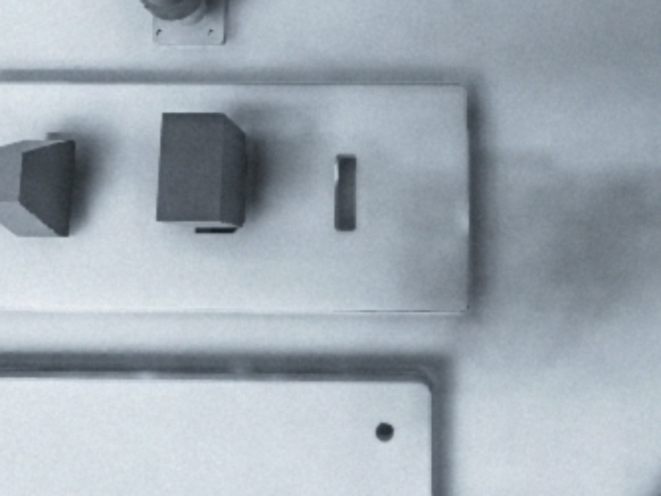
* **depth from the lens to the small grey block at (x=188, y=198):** 4 inches
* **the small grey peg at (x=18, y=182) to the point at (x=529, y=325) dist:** 4 inches
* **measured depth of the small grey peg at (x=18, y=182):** 4 inches
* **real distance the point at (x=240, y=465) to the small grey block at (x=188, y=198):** 2 inches
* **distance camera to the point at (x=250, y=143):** 5 inches
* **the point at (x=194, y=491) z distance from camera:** 5 inches
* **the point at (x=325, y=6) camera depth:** 5 inches
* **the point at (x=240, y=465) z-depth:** 5 inches
